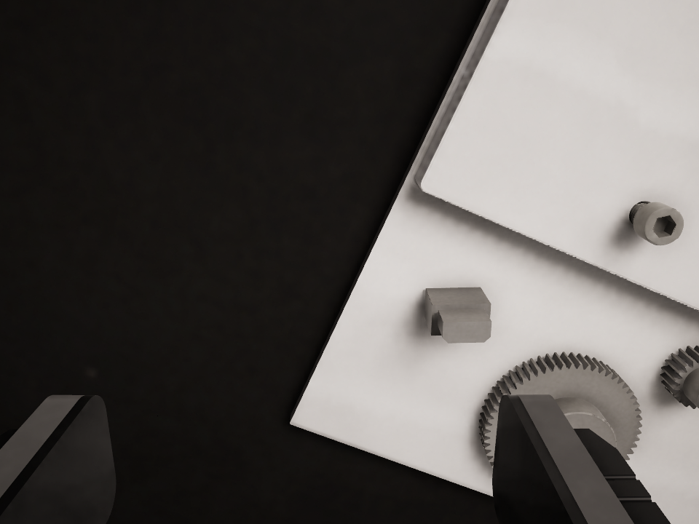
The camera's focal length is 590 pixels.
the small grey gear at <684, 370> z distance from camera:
23 cm
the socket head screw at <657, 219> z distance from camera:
19 cm
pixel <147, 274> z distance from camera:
23 cm
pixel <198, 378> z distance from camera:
24 cm
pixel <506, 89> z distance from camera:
19 cm
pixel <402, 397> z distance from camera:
24 cm
